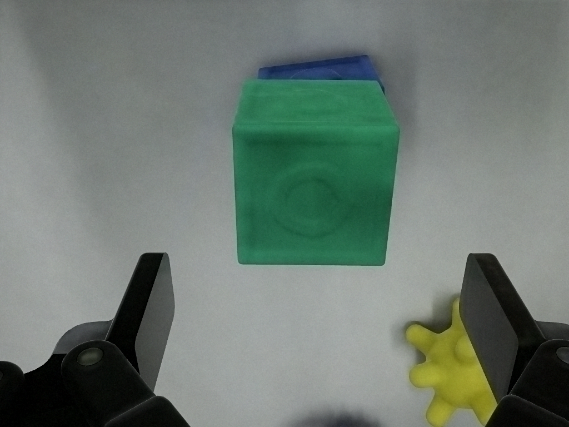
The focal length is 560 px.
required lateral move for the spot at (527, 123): right
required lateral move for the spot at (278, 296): left
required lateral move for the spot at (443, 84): right
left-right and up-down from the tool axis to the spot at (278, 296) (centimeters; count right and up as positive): (-1.3, -12.1)
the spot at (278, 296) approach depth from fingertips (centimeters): 13.4
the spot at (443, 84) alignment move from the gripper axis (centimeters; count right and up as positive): (7.0, 1.2)
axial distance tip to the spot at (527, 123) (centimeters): 13.3
